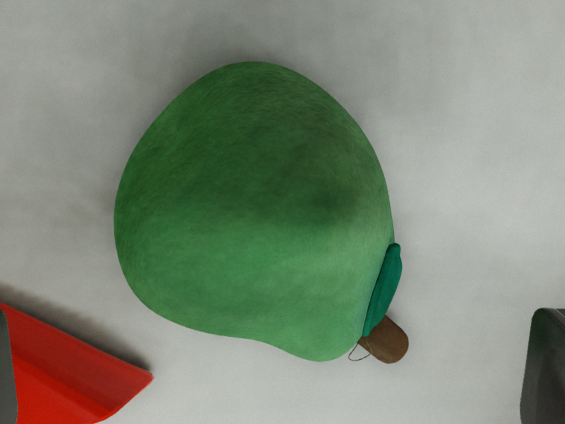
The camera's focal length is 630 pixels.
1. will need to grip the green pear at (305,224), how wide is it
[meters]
roughly 0.061 meters
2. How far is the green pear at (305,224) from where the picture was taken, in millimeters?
roughly 125 millimeters
